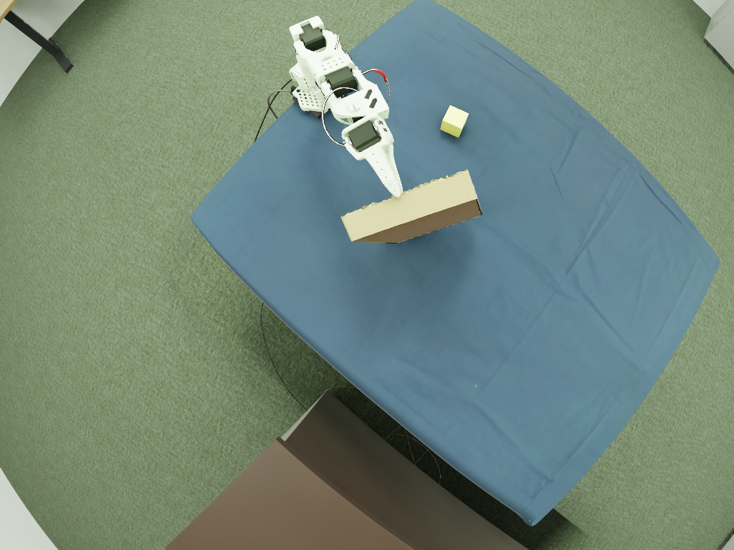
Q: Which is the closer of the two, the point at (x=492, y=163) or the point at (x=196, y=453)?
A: point at (x=492, y=163)
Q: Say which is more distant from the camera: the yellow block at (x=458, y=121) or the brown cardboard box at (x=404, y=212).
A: yellow block
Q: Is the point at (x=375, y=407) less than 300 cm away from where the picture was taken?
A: Yes
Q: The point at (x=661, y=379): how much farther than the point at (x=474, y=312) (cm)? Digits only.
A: 62.3
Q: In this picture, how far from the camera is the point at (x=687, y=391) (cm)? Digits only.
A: 127.6
